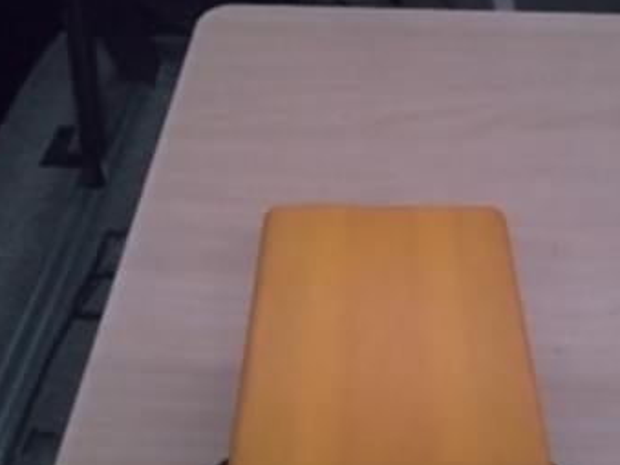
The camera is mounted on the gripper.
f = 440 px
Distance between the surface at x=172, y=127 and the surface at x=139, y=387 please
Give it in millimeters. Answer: Looks like 157mm.
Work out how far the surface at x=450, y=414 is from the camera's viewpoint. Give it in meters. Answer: The depth is 0.092m.
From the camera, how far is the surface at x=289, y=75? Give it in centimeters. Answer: 30.0cm.
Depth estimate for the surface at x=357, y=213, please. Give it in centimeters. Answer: About 12.3cm from the camera.
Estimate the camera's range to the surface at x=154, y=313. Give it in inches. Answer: About 8.8in.
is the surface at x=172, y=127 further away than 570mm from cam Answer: no
